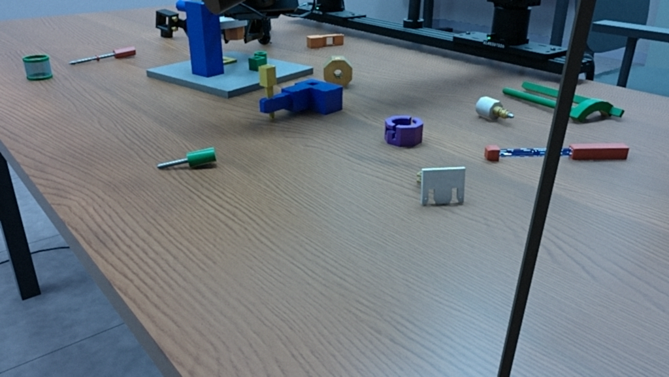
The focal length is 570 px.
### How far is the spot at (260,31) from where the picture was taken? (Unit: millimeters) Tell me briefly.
Looks like 1000 mm.

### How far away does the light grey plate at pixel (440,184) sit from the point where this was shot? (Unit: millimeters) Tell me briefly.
Roughly 526 mm from the viewpoint.

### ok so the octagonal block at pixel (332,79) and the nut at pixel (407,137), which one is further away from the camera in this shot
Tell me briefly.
The octagonal block is the more distant one.

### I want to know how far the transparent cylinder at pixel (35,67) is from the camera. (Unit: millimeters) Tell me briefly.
917 mm.

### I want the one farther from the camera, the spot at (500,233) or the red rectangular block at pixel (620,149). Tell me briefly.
The red rectangular block at pixel (620,149), by depth.

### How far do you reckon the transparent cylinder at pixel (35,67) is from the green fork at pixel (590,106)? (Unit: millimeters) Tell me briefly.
About 831 mm, straight-line.

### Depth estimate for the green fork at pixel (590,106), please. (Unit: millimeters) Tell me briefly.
Depth: 742 mm.

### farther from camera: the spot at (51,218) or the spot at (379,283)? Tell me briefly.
The spot at (51,218) is farther.

